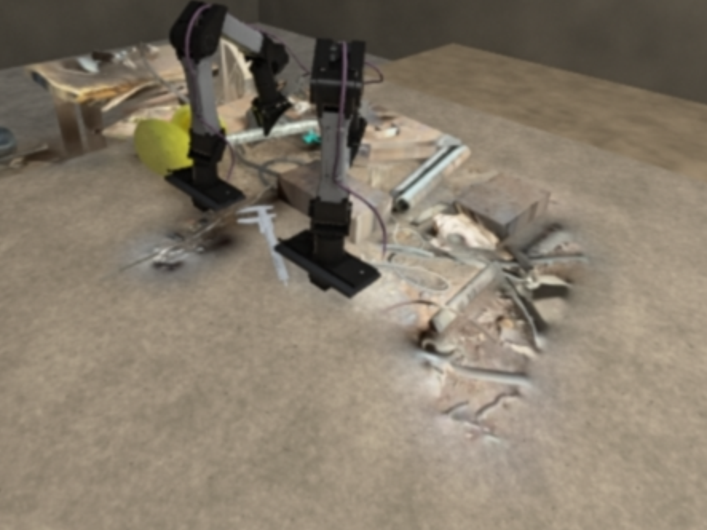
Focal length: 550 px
is the camera less than 3 m away from the brownish-grey block at column 492, row 208
=> yes
Roughly how far is the brownish-grey block at column 492, row 208 from point column 265, row 171 in the actual scene in m? Use a full sentence.
=> The distance of the brownish-grey block at column 492, row 208 from point column 265, row 171 is about 0.64 m.
Tell me: point column 284, row 96 or point column 300, row 251, which is nearer the camera? Use a full sentence.
=> In this photo, of point column 284, row 96 and point column 300, row 251, the one closer to the camera is point column 300, row 251.
Point column 316, row 222 is how far from the camera in m? Use a full sentence.
=> Point column 316, row 222 is at a depth of 1.14 m.
Point column 265, row 171 is how far from the camera in m? Use a full sentence.
=> The camera sees point column 265, row 171 at a depth of 1.56 m.
